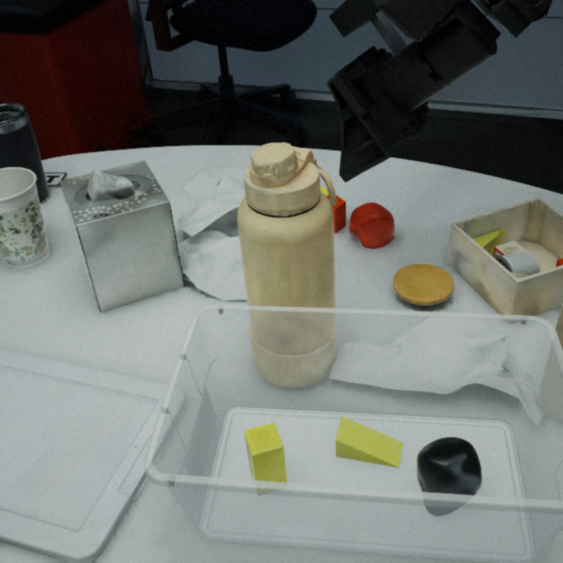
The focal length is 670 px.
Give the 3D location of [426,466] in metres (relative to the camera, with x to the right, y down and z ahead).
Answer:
(0.122, 0.156, 0.568)

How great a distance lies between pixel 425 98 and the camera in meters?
0.69

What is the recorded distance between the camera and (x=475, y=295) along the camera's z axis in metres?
0.81

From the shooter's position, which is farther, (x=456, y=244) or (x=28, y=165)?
(x=28, y=165)

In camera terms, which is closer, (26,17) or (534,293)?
(534,293)

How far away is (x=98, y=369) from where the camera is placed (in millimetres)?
737

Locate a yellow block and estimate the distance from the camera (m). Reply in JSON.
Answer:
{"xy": [261, 464], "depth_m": 0.583}

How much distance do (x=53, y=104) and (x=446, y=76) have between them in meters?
1.90

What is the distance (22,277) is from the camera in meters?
0.90

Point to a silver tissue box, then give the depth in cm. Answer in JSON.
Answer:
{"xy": [122, 236], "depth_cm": 78.2}

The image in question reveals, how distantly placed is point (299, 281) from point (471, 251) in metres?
0.28

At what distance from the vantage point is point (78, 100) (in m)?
2.34

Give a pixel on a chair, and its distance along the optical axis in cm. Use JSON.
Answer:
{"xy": [248, 18], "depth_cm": 231.5}

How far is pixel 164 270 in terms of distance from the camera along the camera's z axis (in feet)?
2.73

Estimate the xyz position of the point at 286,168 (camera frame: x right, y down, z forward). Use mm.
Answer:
(4, -96, 572)

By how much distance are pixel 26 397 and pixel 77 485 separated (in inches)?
5.48

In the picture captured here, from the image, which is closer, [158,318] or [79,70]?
[158,318]

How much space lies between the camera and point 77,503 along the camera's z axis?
609 mm

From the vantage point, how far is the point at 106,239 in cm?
77.6

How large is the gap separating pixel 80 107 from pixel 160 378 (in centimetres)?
185.8
